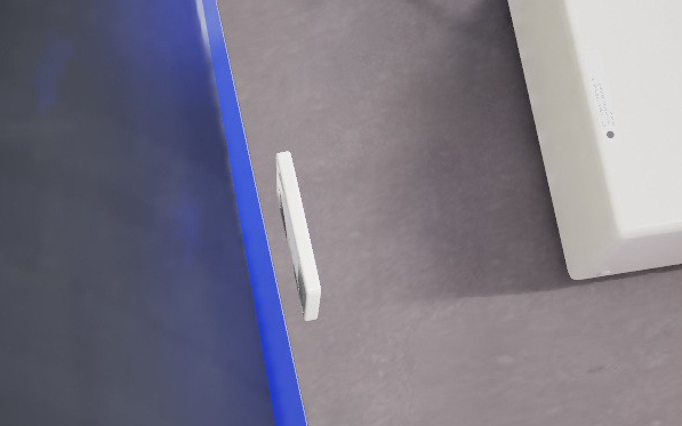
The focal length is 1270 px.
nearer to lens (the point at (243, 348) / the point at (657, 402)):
the point at (657, 402)
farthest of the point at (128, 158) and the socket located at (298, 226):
the point at (128, 158)
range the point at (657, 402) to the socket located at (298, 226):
2.2 feet
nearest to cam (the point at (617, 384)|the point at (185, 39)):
the point at (617, 384)
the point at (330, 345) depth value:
4.1 feet
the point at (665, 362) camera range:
4.2 feet
